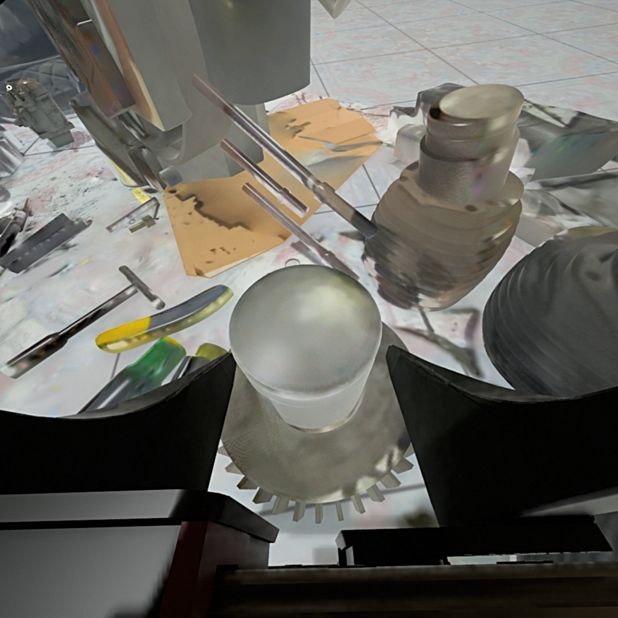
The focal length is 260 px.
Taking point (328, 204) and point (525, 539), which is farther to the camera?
point (328, 204)

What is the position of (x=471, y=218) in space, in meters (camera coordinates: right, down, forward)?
(0.121, -0.067, 0.197)

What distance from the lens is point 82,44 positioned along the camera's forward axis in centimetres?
19.5

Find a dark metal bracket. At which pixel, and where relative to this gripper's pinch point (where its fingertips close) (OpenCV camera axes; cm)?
(46,240), offset (-31.9, -10.4, 17.6)

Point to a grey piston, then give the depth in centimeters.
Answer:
[326,319], 9.7 centimeters

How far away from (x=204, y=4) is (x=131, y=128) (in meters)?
0.191

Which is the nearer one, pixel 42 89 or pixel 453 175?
pixel 453 175

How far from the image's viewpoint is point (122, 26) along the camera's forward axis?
0.552ft

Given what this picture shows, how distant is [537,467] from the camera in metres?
0.054

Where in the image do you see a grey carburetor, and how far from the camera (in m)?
(52, 120), 0.459 m

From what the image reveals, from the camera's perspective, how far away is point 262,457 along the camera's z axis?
0.426 feet

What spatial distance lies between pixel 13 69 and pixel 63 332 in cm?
66.0

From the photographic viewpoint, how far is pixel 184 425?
96 mm

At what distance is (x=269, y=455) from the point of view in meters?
0.130

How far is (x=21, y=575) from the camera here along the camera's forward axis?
25 millimetres

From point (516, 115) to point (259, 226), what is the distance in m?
0.250

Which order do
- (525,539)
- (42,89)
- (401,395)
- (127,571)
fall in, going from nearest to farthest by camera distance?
(127,571) < (525,539) < (401,395) < (42,89)

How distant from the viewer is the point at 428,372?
0.099 m

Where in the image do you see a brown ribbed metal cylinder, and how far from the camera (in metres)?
(439, 211), 0.204 metres

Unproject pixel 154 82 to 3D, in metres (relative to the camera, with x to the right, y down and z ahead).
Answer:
(-0.114, -0.167, 0.195)

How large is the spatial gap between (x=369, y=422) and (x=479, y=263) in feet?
0.518
